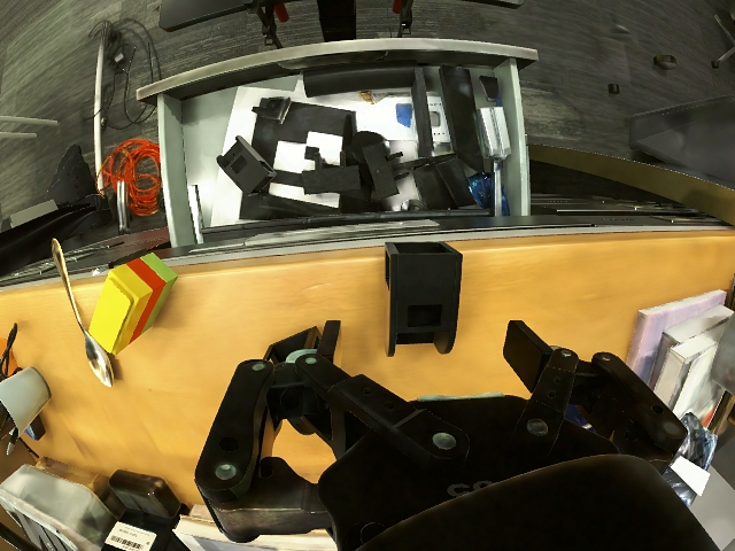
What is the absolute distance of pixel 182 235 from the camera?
0.426 meters

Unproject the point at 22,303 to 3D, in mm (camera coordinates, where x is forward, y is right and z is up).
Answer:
(237, -434, -35)

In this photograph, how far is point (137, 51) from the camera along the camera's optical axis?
91.1 centimetres

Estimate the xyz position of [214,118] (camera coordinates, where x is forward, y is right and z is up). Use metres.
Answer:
(0.416, -0.235, 0.240)

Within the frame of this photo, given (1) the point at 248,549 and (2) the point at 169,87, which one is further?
(2) the point at 169,87

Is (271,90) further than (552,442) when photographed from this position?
Yes

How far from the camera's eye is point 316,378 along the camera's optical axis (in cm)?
9.9

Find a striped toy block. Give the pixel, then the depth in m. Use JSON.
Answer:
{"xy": [122, 281], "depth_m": 0.176}

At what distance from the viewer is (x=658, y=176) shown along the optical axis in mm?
438

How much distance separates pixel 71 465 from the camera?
1.042 feet

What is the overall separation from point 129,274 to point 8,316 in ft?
1.091

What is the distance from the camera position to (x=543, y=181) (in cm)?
113.6

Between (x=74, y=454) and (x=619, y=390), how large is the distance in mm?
653

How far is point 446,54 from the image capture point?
37.9 centimetres

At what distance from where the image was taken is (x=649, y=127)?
0.962 meters

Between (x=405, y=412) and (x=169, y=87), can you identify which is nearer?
(x=405, y=412)

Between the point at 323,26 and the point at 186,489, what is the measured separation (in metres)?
0.878

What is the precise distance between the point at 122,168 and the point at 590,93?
2.070m
